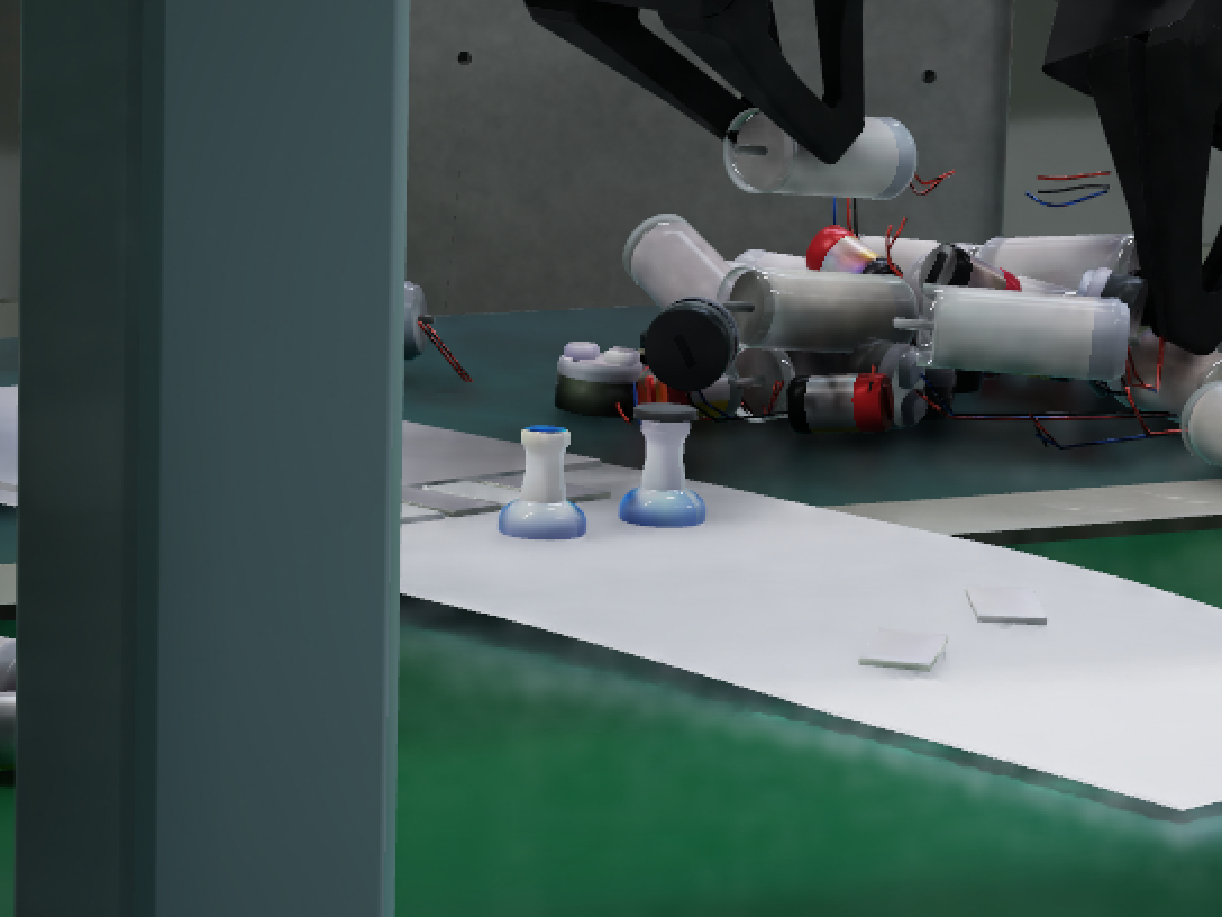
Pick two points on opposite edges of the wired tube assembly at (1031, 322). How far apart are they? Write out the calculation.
True size: about 2.1 cm
Endpoints: (1024, 375), (1036, 292)
Apparent size = sqrt((1036 - 1024)^2 + (375 - 292)^2) = 84 px
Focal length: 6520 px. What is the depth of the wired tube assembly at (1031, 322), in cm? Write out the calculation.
Depth = focal length * true size / apparent size = 6520 * 2.1 / 84 = 163.0 cm
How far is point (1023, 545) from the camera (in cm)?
151.1
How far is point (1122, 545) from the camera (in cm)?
151.7
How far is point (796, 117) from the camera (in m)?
1.572
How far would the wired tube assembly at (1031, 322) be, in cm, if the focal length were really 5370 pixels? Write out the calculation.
Depth = focal length * true size / apparent size = 5370 * 2.1 / 84 = 134.2 cm
